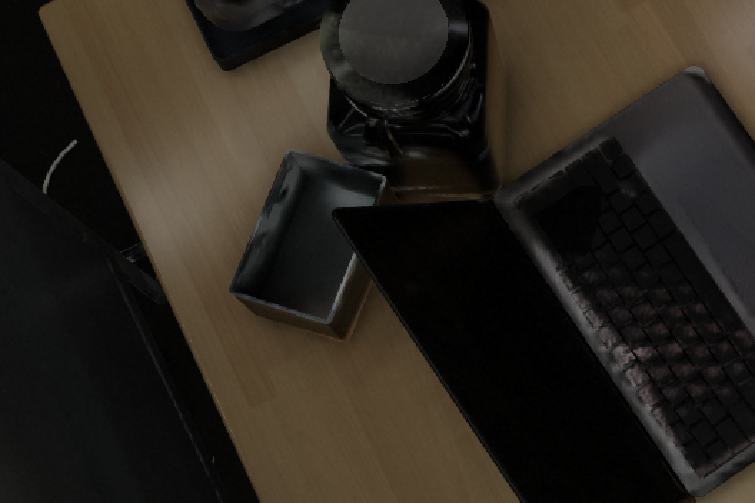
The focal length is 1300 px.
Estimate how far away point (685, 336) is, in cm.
108.5
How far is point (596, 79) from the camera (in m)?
1.159
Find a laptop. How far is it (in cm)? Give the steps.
Location: (571, 323)
Opposite edges: (537, 165), (740, 470)
Size in pixels = sqrt((740 - 537)^2 + (470 - 165)^2) = 366 px
True size: about 31.4 cm
Depth = focal length * true size / size in pixels = 1300 * 31.4 / 366 = 111.5 cm
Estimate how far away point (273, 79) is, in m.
1.188
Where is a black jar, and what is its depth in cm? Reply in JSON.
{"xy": [423, 60], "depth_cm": 97.6}
